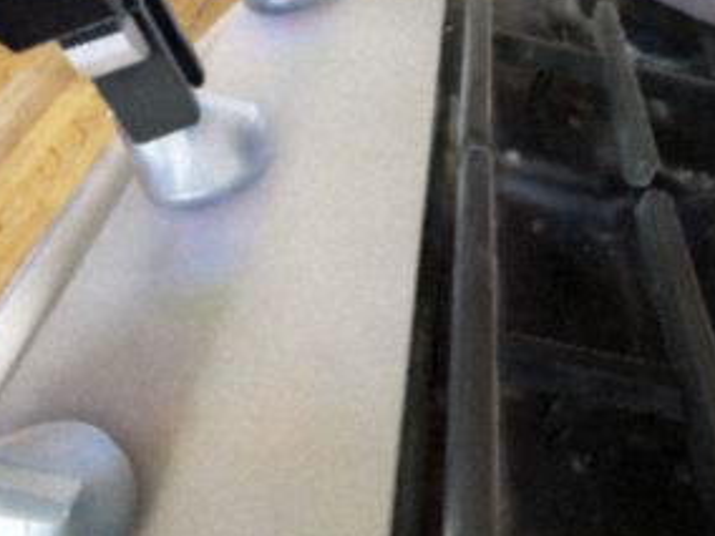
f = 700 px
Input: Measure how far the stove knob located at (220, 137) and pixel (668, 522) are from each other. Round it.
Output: approximately 17 centimetres
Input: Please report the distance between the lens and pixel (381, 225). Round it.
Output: approximately 20 centimetres
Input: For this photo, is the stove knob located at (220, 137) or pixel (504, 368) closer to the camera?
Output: pixel (504, 368)
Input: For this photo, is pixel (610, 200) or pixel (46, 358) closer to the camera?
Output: pixel (46, 358)
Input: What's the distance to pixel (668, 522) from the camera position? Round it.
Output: approximately 20 centimetres
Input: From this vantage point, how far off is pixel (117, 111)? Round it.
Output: approximately 20 centimetres
